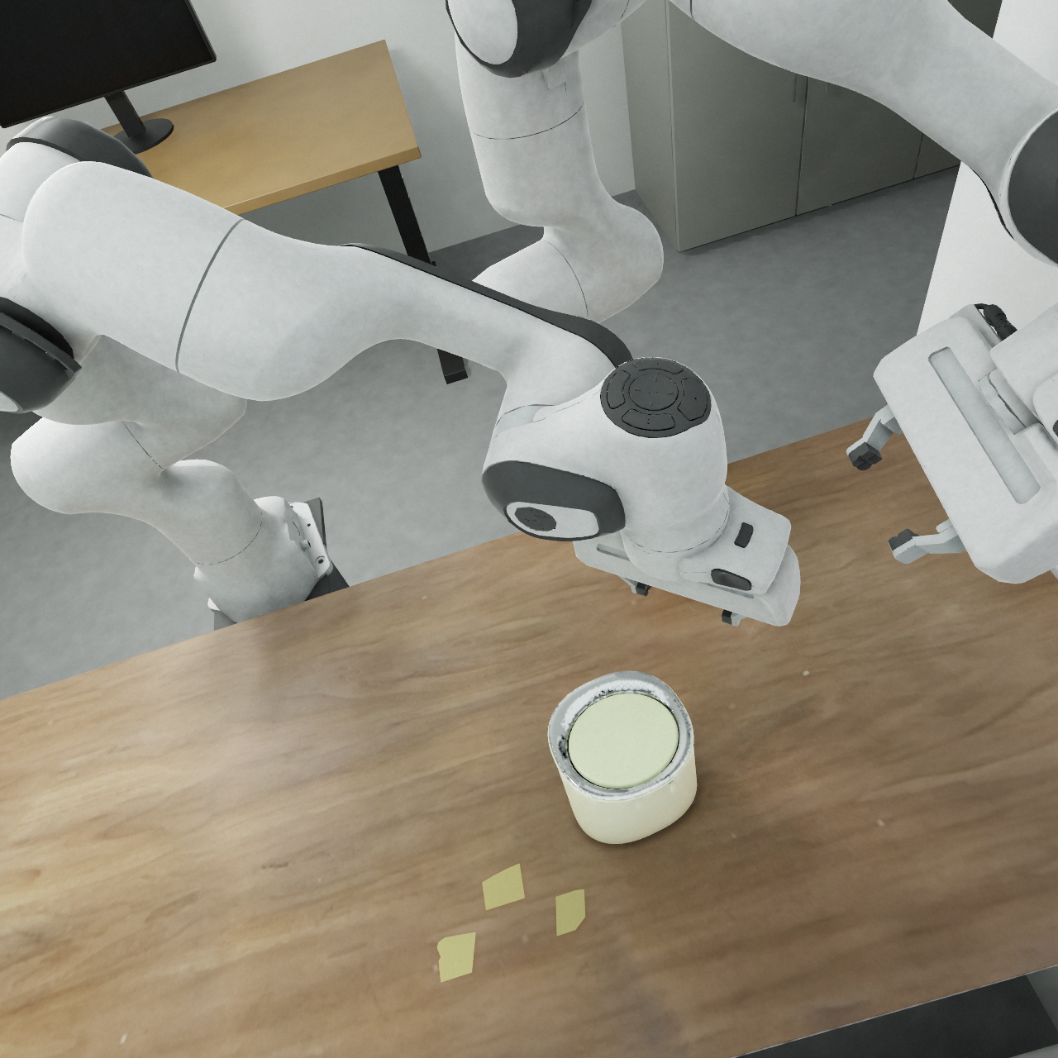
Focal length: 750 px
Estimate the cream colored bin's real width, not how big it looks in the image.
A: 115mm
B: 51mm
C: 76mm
A
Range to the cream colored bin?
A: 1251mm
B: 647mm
B
